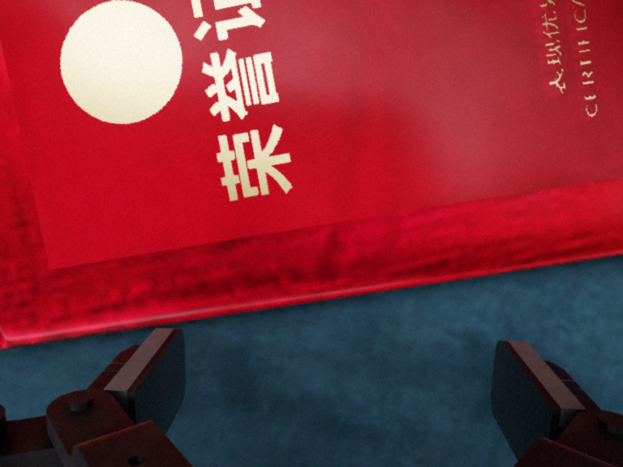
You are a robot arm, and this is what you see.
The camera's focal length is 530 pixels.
Question: please estimate depth for the point at (561, 415)
Answer in millimetres. Just the number.
Answer: 107

Question: From where the camera stands, is the point at (128, 355) or the point at (166, 186) closer?
Answer: point at (128, 355)

Question: Distance of the point at (345, 219) from the lens (millimetres)? Just the number.
Answer: 157

Question: The point at (143, 150) is how far from the camera (millimetres)? Just the number.
Answer: 157

Question: Could you estimate how far the point at (418, 162) is from the camera (millimetres)? Just the number.
Answer: 154

Question: distance from camera to the point at (425, 87) (millimetres)? Just the number.
Answer: 152

Question: Measure how far the point at (425, 87) and the point at (128, 355) are from each other. Answer in millimetres. Just the number.
Answer: 109

